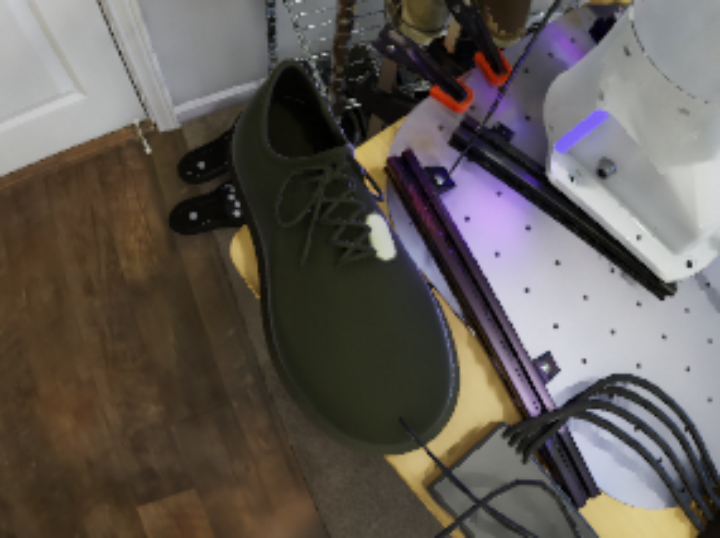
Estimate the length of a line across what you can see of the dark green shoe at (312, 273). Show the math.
Physical size ≈ 11.6 cm
Endpoints: (260, 301), (394, 232)
Apparent size = sqrt((394 - 260)^2 + (301 - 232)^2) = 151 px
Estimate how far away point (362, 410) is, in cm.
39.5
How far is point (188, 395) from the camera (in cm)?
124.9
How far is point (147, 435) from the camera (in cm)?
121.1
